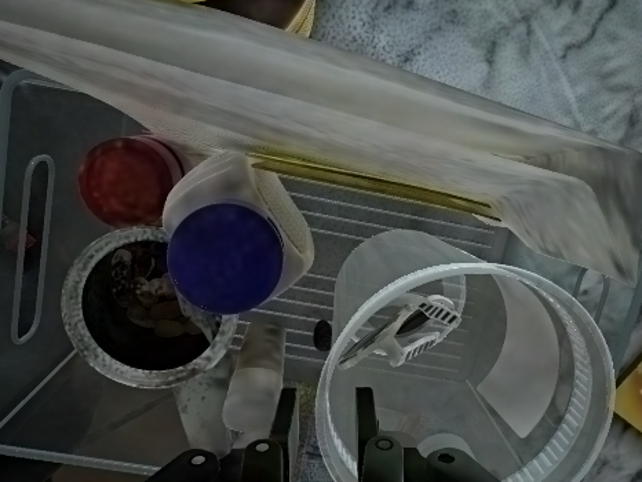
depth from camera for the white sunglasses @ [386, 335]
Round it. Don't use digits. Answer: Twenty-two centimetres.
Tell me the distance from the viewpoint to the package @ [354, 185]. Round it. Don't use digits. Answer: Fifteen centimetres.
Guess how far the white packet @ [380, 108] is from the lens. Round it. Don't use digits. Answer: Twelve centimetres.
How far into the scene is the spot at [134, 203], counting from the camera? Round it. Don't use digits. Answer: Twenty-four centimetres.
